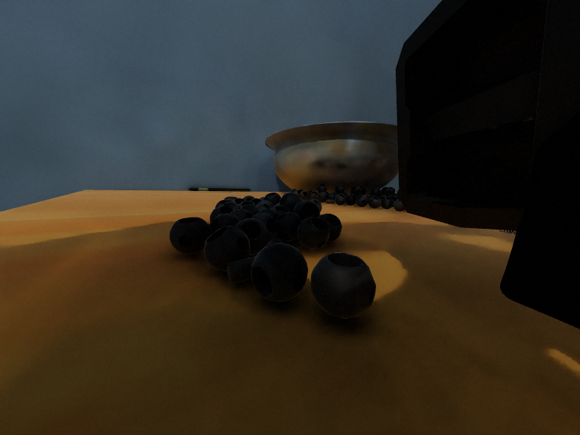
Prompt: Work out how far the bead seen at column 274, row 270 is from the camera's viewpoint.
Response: Roughly 5.5 cm.

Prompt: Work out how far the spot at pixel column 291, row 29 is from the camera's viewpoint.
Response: Roughly 52.1 cm.

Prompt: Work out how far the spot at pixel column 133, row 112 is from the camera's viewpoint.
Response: Roughly 38.9 cm.

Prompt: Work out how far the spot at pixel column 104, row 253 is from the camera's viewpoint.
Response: Roughly 9.3 cm.

